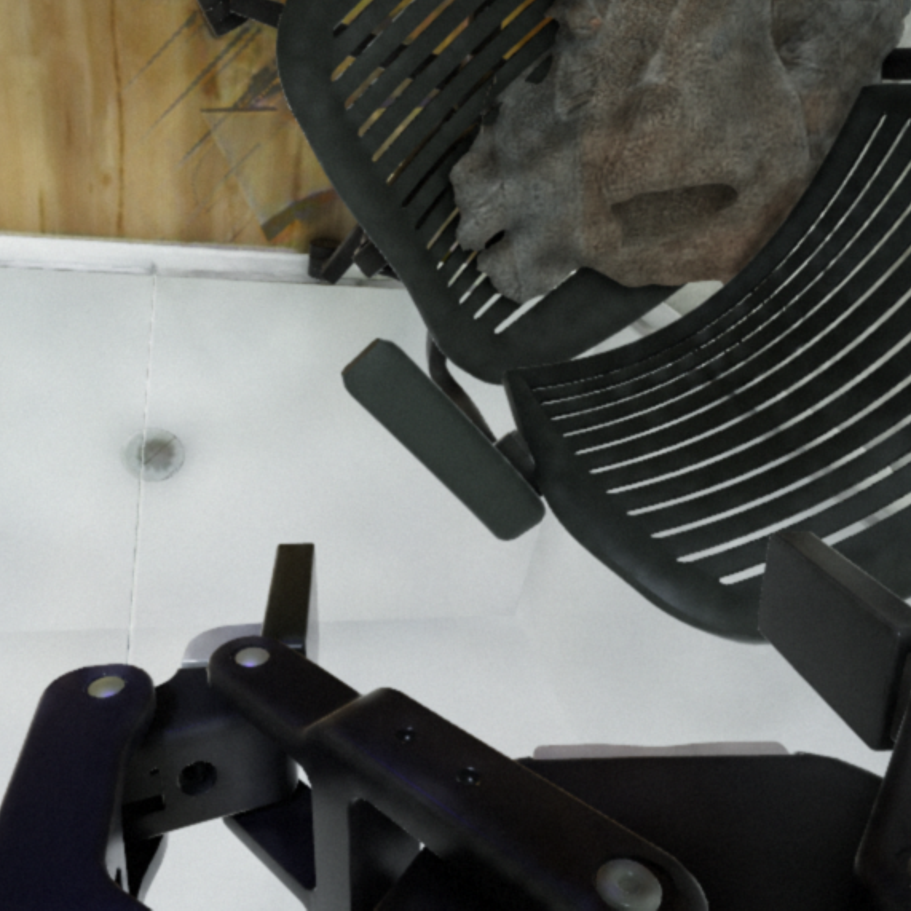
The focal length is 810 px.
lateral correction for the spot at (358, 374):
left
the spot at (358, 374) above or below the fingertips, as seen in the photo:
above
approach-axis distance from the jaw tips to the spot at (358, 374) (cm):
43.9
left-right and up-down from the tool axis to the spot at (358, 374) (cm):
left: 2.7; down: 6.2
